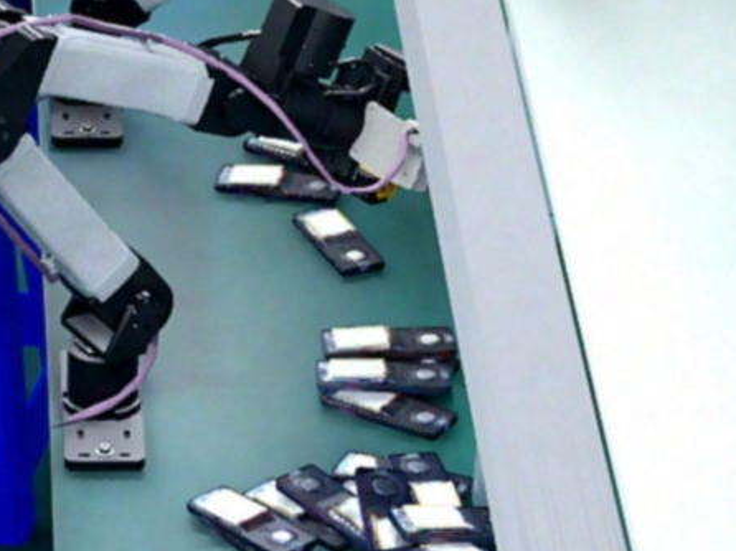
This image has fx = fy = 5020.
What margin of depth does the heaped phone at (x=446, y=527) have over point (x=654, y=310)?

about 66 cm

Depth of point (x=91, y=230) from the viewer?

about 428 cm

Tell me how far it is between the heaped phone at (x=446, y=527) and point (x=91, y=230).

about 40 cm

